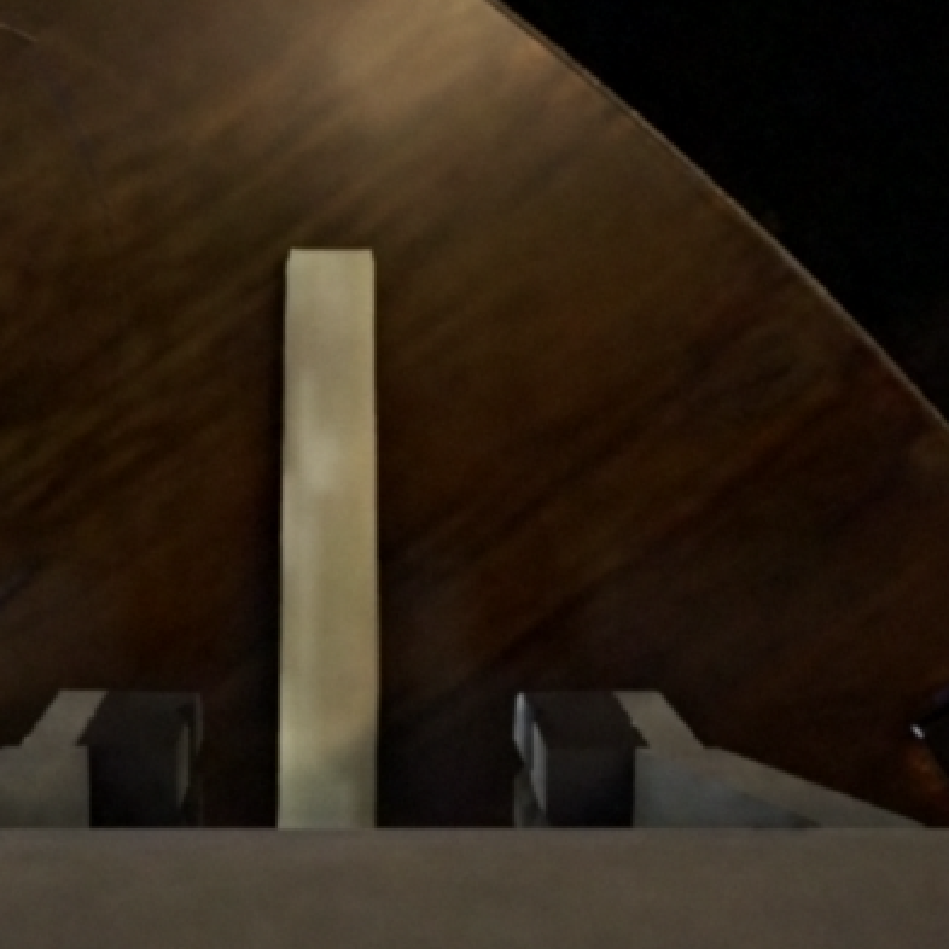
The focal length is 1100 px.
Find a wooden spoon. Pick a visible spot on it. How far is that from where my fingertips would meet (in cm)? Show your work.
Where the fingertips would meet: at (358, 752), depth ≈ 12.0 cm
Wooden spoon: at (312, 472), depth ≈ 12.3 cm
Ahead = object depth - fingertip depth = 12.3 - 12.0 = 0.3 cm
Right of the fingertips ≈ -0.5 cm
Down from the fingertips ≈ -3.1 cm
Straight-line distance = √(ahead² + right² + down²) = √(0.3² + (-0.5)² + (-3.1)²) = 3.2 cm
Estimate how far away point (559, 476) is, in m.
0.128
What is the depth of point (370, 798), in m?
0.129
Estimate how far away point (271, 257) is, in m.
0.122
